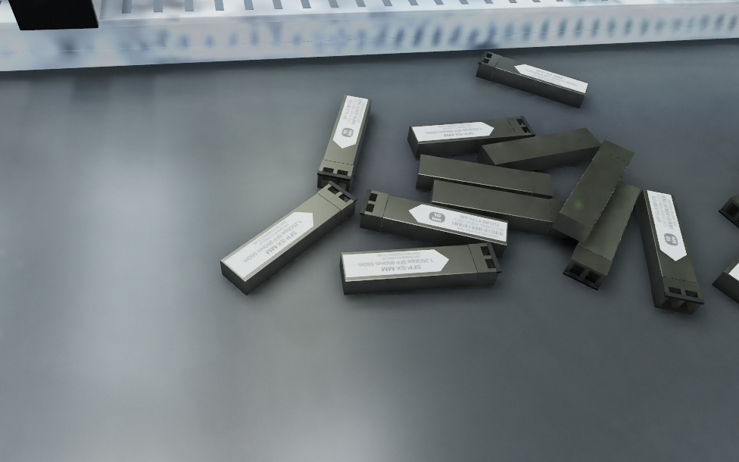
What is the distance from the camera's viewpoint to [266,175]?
0.775 ft

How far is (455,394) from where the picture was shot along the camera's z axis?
7.02 inches

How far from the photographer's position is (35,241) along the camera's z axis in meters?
0.202

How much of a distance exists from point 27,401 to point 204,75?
174mm

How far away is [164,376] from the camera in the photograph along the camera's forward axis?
17.2 centimetres

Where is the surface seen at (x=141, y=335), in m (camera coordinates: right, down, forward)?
(-0.074, 0.034, 0.181)

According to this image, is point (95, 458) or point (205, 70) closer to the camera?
point (95, 458)

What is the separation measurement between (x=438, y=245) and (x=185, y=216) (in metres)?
0.100

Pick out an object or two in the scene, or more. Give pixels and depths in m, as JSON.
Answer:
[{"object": "transceiver", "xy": [466, 228], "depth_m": 0.215}]

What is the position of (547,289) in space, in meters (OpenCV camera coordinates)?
(0.067, 0.022, 0.210)

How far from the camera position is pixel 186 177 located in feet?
0.757

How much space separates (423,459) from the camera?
164 mm

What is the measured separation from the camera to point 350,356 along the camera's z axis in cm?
18.4

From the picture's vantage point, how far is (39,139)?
237 mm

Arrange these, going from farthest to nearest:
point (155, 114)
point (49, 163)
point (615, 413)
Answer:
point (155, 114), point (49, 163), point (615, 413)

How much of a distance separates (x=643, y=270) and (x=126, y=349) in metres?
0.192

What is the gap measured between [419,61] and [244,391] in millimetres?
208

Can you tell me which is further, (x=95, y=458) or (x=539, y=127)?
(x=539, y=127)
